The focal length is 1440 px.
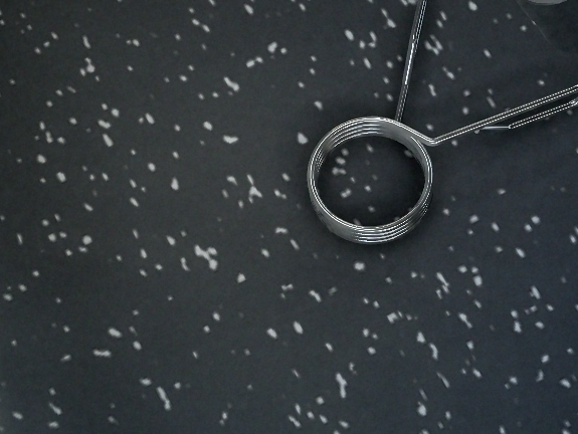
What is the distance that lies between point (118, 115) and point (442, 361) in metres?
0.201

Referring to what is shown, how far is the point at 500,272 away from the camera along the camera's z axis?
660mm

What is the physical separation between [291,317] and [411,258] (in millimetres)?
62

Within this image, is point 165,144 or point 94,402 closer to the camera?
point 94,402

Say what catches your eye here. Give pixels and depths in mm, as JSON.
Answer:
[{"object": "silver spring clip", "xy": [353, 127], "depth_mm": 675}]

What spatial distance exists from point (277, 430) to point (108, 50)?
0.215 metres

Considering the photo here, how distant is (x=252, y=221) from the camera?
680 mm

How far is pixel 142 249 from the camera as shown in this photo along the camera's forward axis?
0.678 metres

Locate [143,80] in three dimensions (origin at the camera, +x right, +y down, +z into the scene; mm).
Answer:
(-72, -67, 714)

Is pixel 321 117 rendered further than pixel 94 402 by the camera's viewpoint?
Yes

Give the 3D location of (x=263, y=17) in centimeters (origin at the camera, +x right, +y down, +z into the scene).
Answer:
(-1.3, -10.0, 72.3)

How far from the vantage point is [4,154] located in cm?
70.4

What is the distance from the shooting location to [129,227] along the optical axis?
68.4 centimetres

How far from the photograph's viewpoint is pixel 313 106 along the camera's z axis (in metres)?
0.701

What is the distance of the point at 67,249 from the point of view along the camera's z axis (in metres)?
0.682

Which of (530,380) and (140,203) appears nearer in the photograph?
(530,380)

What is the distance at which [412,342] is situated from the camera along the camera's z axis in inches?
25.61

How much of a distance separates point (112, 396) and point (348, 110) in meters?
0.178
